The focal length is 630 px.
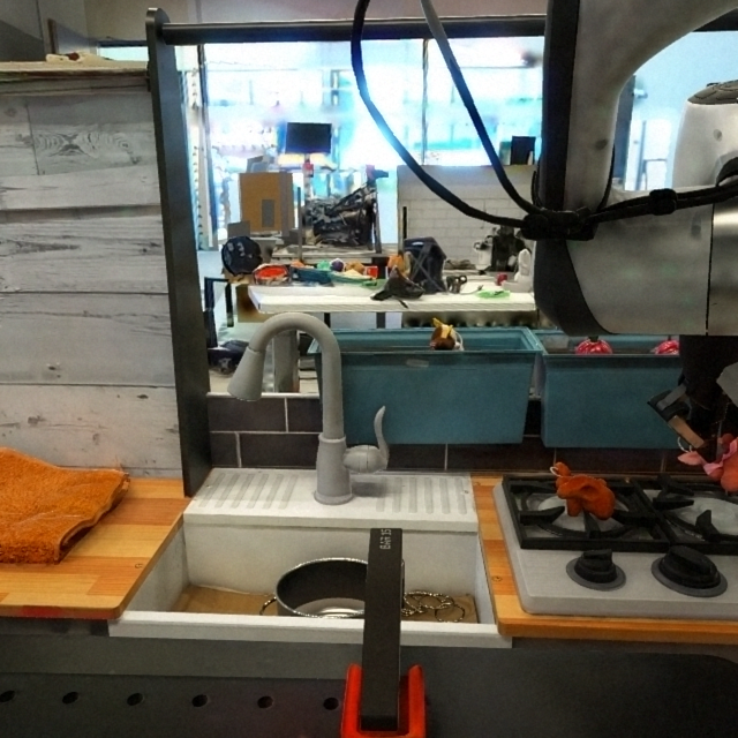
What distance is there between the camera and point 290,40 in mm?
637

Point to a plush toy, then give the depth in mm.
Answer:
[446, 343], 723 mm

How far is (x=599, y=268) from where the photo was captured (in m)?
0.397

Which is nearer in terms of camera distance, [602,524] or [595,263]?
[595,263]

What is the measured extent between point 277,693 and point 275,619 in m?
0.319

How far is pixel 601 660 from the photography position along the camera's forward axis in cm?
28.0

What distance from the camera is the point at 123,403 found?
2.505ft

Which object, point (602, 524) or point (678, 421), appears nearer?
point (678, 421)

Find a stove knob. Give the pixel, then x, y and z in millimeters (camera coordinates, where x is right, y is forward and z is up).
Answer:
(687,573), at (272, 540, -174)

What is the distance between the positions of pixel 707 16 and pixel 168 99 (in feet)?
1.755

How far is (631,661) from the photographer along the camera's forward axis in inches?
10.99

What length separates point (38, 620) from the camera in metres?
0.574

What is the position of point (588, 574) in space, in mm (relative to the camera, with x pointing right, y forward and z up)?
(190, 549, -178)

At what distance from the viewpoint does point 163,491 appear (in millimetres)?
753

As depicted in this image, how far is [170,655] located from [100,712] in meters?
0.047

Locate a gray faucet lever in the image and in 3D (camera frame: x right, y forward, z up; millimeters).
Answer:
[364, 453], at (-5, 708, -95)

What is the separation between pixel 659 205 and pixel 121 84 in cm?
54.6

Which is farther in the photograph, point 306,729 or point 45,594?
point 45,594

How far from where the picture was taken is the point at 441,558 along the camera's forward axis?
69.9 centimetres

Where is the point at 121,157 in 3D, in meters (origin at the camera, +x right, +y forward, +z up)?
(-0.266, 0.682, 0.228)
